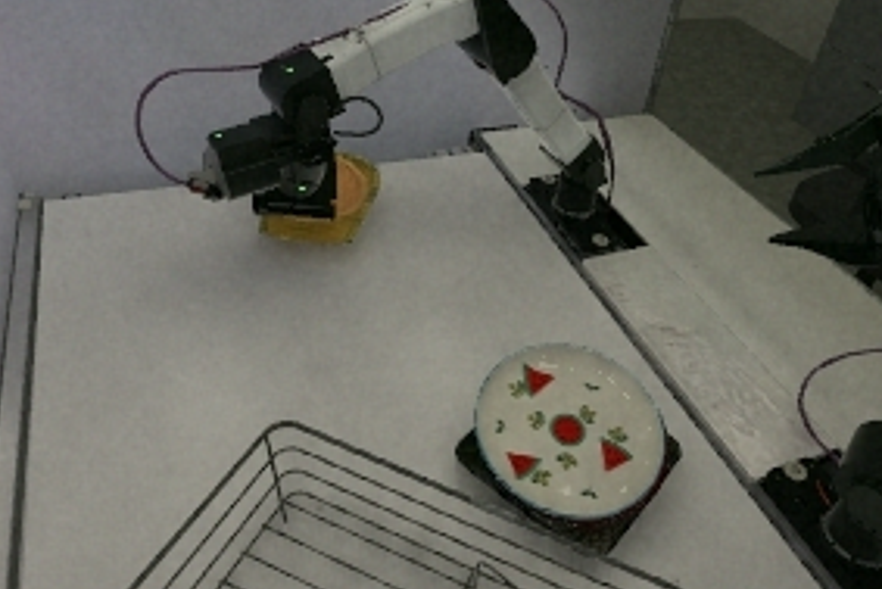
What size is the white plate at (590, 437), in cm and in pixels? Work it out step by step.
Physical size ≈ 20.2 cm
Opposite edges: (500, 361), (638, 500)
Size in the image = √((638 − 500)² + (500 − 361)²) = 196 px
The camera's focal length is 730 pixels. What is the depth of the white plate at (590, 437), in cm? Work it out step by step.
Depth = focal length × physical size / size in the image = 730 × 20.2 / 196 = 75.2 cm
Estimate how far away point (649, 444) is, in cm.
77.2
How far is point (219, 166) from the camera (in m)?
0.762
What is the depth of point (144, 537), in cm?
68.8
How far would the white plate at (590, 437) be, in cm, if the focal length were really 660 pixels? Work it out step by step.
Depth = focal length × physical size / size in the image = 660 × 20.2 / 196 = 68.0 cm
